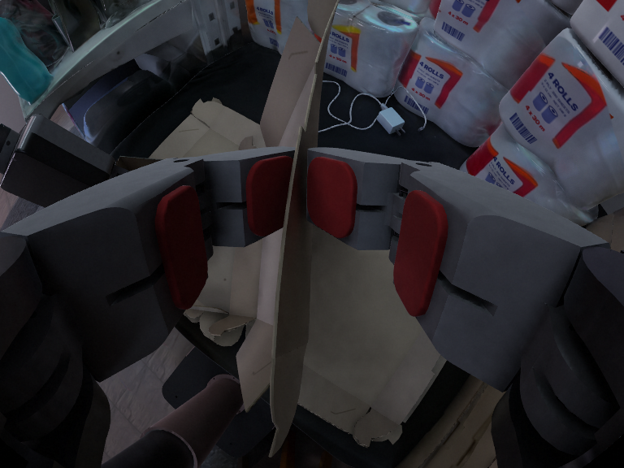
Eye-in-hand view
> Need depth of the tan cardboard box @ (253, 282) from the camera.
Roughly 383 millimeters.
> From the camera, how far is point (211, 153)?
Roughly 479 millimeters.
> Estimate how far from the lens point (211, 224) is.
Roughly 103 millimeters.
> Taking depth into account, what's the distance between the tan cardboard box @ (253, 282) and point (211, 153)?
Roughly 261 millimeters.
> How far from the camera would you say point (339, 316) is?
Roughly 408 millimeters.
